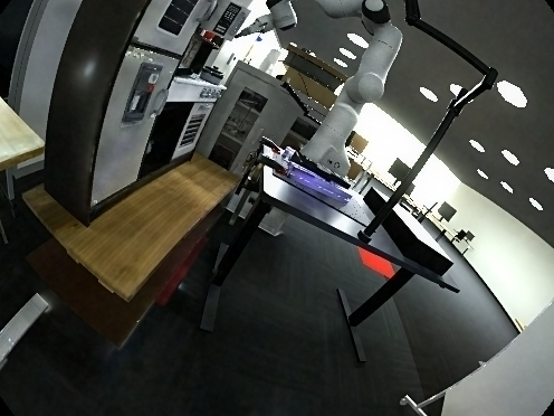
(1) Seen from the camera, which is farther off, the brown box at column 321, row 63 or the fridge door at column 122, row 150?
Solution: brown box
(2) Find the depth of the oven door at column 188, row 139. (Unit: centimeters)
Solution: 121.1
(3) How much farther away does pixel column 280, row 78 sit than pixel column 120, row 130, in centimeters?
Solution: 91.0
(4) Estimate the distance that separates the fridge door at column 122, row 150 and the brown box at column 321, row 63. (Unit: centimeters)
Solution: 134.5
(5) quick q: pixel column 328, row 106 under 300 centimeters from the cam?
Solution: yep
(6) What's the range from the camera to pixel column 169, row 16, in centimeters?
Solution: 42.9
